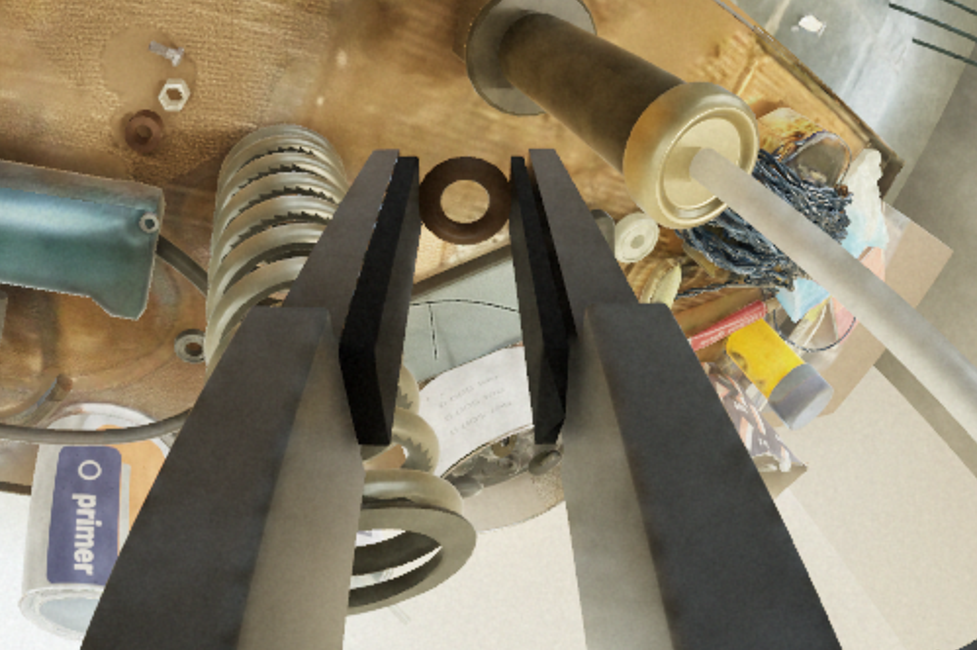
State the distance between the gripper fingertips and the grey cord seen at (94, 437).
a. 0.457 meters
b. 0.259 meters
c. 0.805 meters
b.
How close are the fingertips to the brown flanged cylinder seen at (553, 61), distance-wise?
a. 0.054 meters
b. 0.212 meters
c. 0.107 meters
d. 0.027 meters
c.
